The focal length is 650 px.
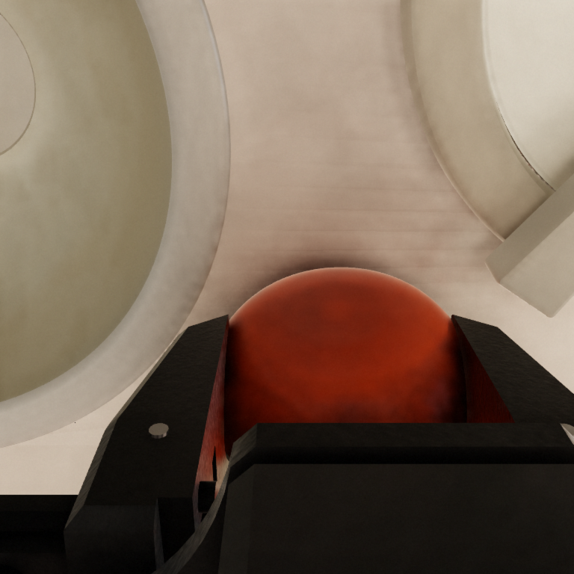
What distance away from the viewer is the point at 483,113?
118mm

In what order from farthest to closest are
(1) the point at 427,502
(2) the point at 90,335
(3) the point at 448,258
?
(2) the point at 90,335, (3) the point at 448,258, (1) the point at 427,502

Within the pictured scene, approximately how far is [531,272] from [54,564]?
0.303 ft

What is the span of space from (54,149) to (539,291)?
135 mm

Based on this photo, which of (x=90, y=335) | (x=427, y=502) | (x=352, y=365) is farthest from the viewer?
(x=90, y=335)

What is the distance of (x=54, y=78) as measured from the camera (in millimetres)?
176

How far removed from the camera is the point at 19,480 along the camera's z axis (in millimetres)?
169

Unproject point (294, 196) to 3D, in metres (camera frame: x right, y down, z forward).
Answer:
(0.001, -0.018, 0.132)

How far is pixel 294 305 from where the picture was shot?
116mm

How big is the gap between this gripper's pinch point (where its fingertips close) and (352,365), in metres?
0.022

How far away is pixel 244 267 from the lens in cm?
14.0

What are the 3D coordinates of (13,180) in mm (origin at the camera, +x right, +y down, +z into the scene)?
(-80, -31, 189)

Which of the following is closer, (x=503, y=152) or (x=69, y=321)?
(x=503, y=152)

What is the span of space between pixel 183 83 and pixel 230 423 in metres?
0.062

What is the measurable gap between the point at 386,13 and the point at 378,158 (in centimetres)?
2.7

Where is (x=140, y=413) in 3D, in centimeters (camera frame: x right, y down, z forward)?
(-2.0, 1.7, 8.9)

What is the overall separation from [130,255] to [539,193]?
9.7cm

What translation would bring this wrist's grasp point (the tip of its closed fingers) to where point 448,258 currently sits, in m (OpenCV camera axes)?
(0.025, -0.023, 0.014)

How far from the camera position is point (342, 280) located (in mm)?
121

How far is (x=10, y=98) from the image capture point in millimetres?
180

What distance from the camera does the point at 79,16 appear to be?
0.530ft

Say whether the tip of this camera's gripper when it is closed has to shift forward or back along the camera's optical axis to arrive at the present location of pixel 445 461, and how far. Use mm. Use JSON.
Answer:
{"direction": "back", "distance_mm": 75}

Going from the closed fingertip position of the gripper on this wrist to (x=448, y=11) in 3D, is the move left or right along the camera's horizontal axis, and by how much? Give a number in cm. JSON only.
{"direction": "right", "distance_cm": 1.7}

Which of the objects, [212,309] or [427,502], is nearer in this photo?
[427,502]

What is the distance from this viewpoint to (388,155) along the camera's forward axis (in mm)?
129

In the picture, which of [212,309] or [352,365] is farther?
[212,309]
